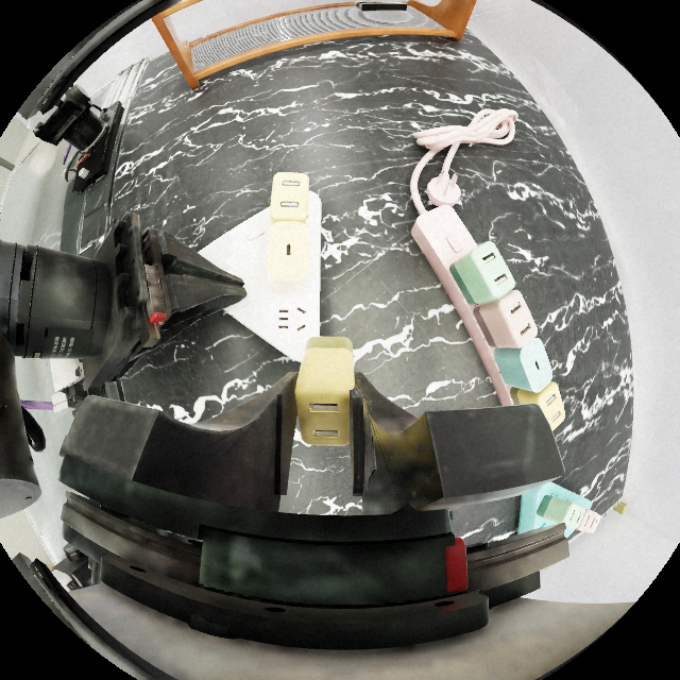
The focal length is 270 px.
- Am I closer to the pink plug at (496, 316) or to the yellow-orange plug at (283, 244)?
- The yellow-orange plug
- The pink power strip at (439, 227) — how far ahead of the fingertips along the approach axis? Use inches.
- 5.6 inches
- Is the target, the green plug at (476, 286), left or right of where the fingers are?
- Right
- Left or right of the gripper: the coiled pink cable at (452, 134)?
- Right
